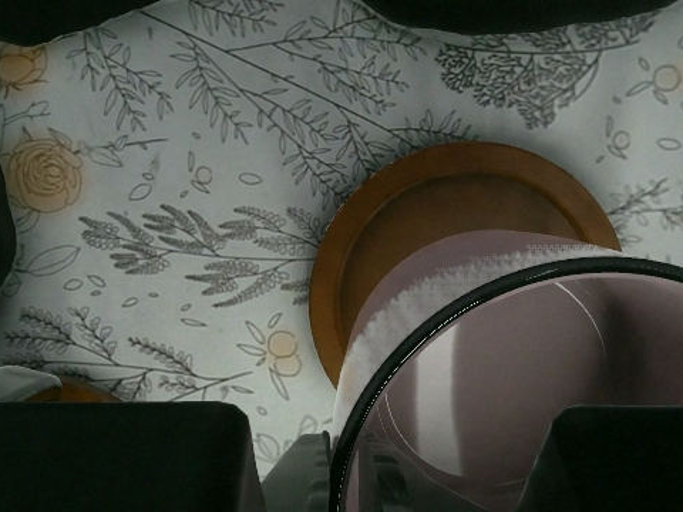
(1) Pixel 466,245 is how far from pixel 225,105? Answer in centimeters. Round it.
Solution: 13 centimeters
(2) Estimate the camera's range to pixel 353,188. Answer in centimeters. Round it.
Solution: 26 centimeters
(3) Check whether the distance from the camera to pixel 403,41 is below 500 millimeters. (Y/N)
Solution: Y
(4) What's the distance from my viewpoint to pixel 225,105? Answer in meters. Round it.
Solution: 0.26 meters
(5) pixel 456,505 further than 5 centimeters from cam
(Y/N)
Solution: Y
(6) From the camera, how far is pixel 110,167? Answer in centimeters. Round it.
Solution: 26 centimeters
